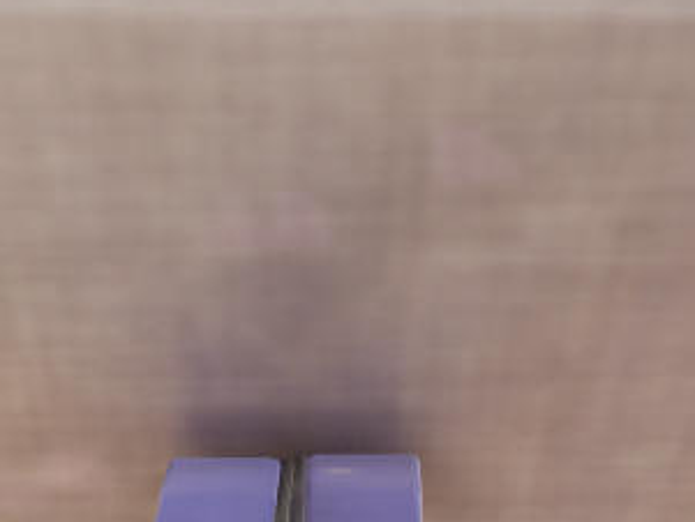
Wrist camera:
Question: Of pixel (497, 40) and pixel (47, 310), which is a longer way from the camera?
Answer: pixel (47, 310)

Question: Pixel (395, 451) is it farther from camera than pixel (647, 114)?
Answer: yes

Question: What distance separates pixel (504, 144) from the camera? A rough figure will do.
Answer: 0.13 m

Question: Measure the straight-line distance from pixel (504, 144) to pixel (395, 451). A rough figure will do.
Answer: 0.04 m

Question: Pixel (135, 84) is how far from the camera? A rough figure will do.
Answer: 0.12 m

